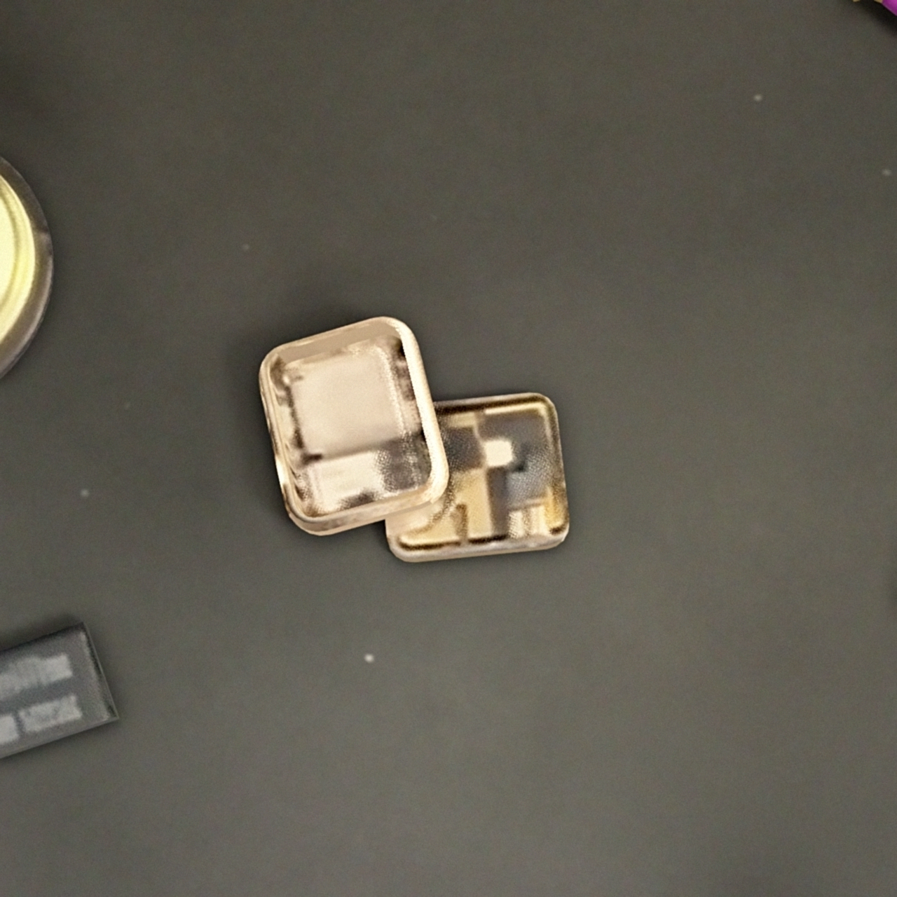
**depth of the dark grey battery**
14.2 inches

**How wide is the beige smartwatch case from the gripper's point of view?**
1.3 inches

**What distance separates the dark grey battery located at (x=55, y=696) from the beige smartwatch case located at (x=361, y=399)?**
3.3 inches

